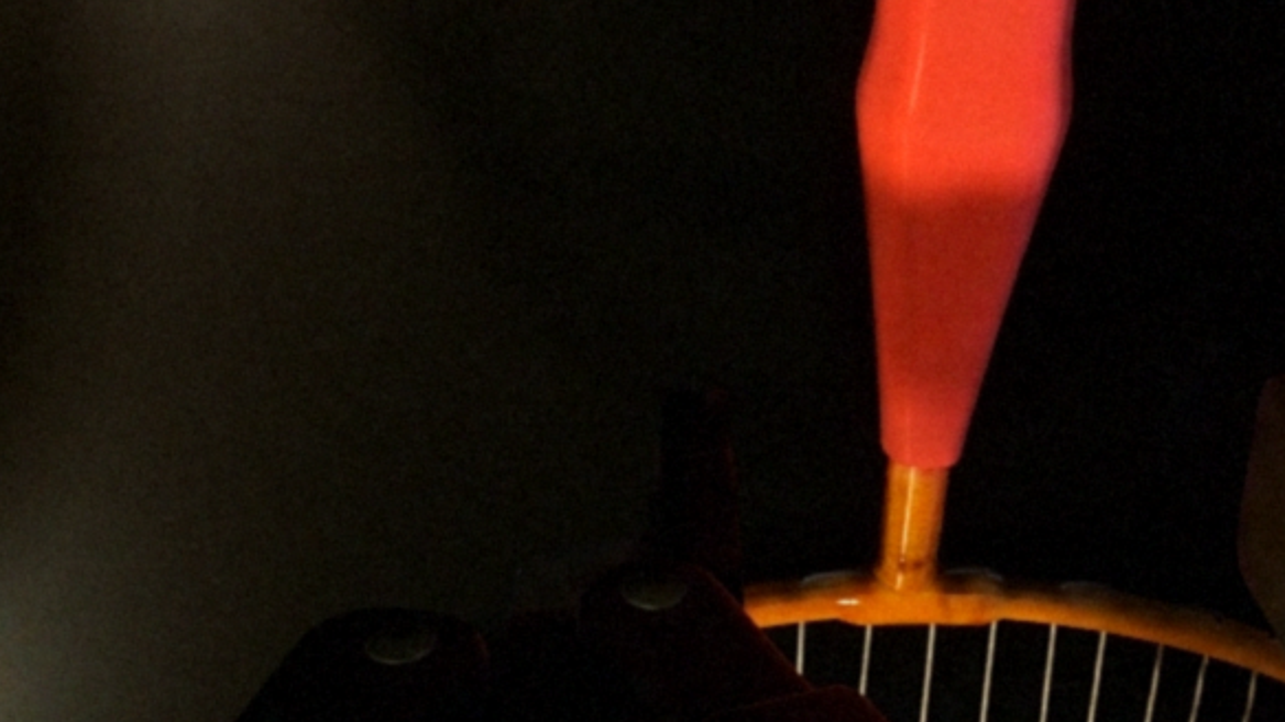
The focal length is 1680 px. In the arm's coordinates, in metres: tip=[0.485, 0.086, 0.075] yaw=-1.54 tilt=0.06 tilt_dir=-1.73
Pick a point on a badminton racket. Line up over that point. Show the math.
Badminton racket: at (931, 133)
Going straight down, the gripper lands at: (880, 240)
Error right in the image: about 0.004 m
Error up in the image: about 0.016 m
Image right, in the arm's axes = (cos(yaw), sin(yaw)) = (cos(-1.54), sin(-1.54)) = (0.031, -1.000)
Image up, in the arm's axes = (-sin(yaw), cos(yaw)) = (1.000, 0.031)
Move = error right * image right + error up * image up = 0.004 * (0.031, -1.000) + 0.016 * (1.000, 0.031) = (0.016, -0.004) m
Goal = tip + move = (0.485, 0.086) + (0.016, -0.004) = (0.501, 0.082) m
Length of the move = sqrt(0.016^2 + (-0.004)^2) = 0.016 m
Already lined up (within 0.02 m)? 0.016 < 0.02, so yes
